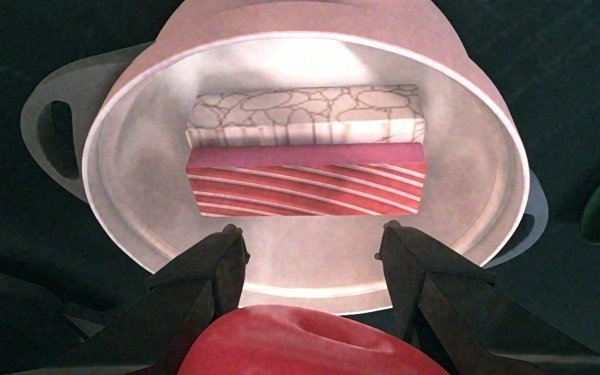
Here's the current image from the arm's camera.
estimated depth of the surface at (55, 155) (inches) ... 4.8
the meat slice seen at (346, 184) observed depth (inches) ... 5.6
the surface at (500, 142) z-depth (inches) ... 4.1
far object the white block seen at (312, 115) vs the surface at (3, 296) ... surface at (3, 296)
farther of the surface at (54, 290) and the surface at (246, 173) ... surface at (54, 290)
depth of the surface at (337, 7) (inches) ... 3.3
